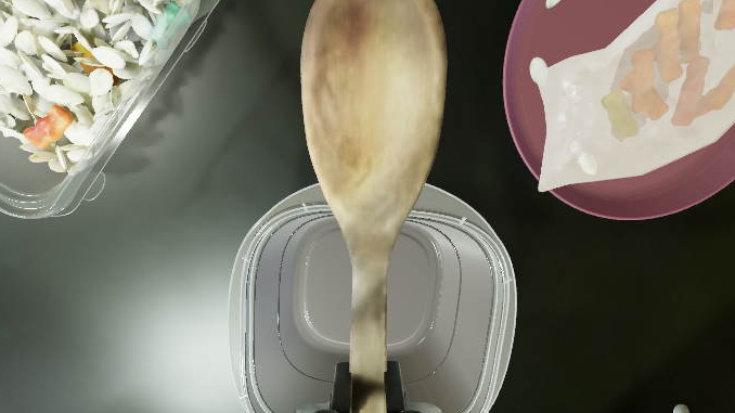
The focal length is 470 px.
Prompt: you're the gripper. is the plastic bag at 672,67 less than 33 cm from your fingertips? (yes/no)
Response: yes

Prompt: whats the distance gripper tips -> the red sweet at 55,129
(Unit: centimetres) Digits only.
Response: 23.5

